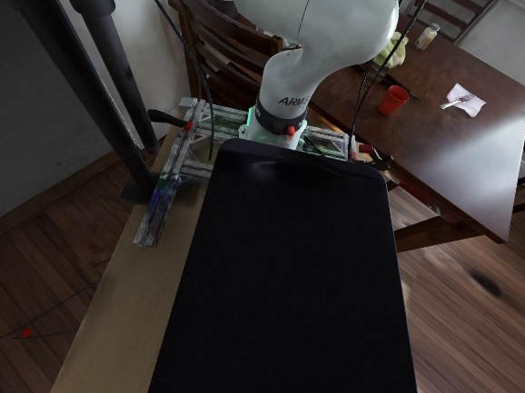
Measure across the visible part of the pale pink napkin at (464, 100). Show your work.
Physical span ≈ 14.3 cm
Endpoints: (450, 91), (479, 110)
Apparent span = √((479 − 450)² + (110 − 91)²) = 35 px
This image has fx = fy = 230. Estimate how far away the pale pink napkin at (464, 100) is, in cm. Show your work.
Depth = focal length × physical span ÷ apparent span = 230 × 14.3 ÷ 35 = 94.0 cm
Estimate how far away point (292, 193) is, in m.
0.343
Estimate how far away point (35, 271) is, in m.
1.054
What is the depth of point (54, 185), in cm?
123.5
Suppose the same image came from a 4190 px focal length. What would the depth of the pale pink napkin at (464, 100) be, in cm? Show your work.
Depth = focal length × physical span ÷ apparent span = 4190 × 14.3 ÷ 35 = 1711.9 cm
